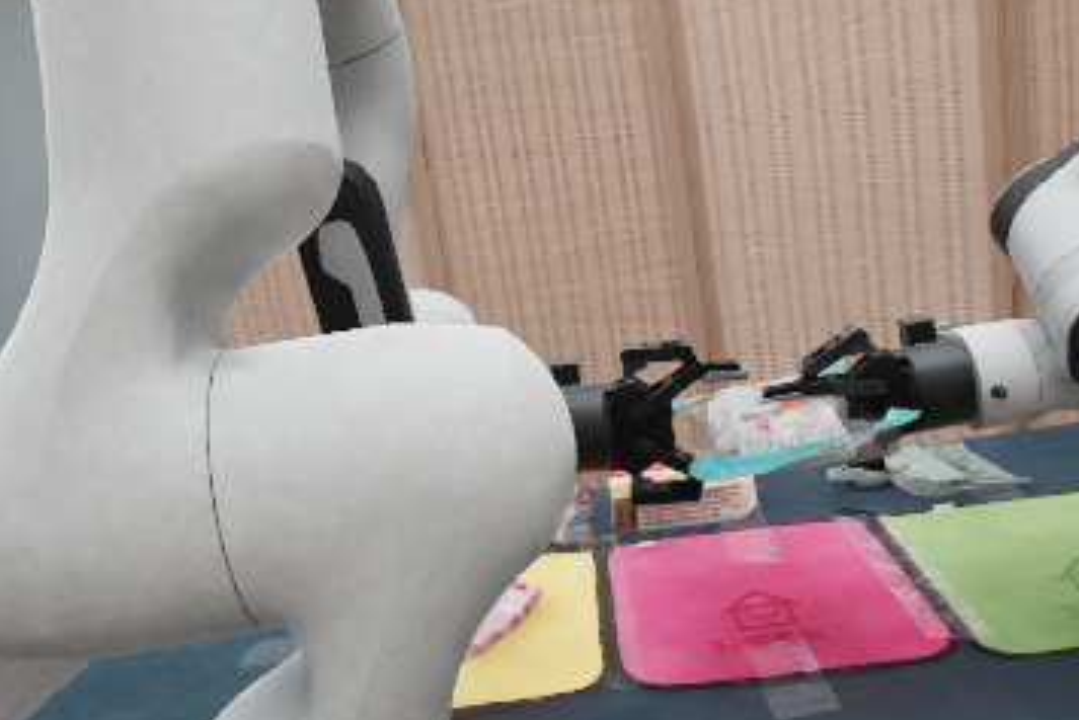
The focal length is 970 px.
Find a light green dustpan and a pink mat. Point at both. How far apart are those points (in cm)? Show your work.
Light green dustpan: at (946, 466), depth ≈ 114.2 cm
Pink mat: at (648, 630), depth ≈ 90.9 cm
Gap across the image ≈ 40.2 cm
Depth gap = 114.2 − 90.9 = 23.3 cm
Distance = √(gap across the image² + depth gap²) = √(40.2² + 23.3²) = 46.5 cm
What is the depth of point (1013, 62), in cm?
149.3
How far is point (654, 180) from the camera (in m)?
1.637
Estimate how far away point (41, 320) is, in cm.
34.1
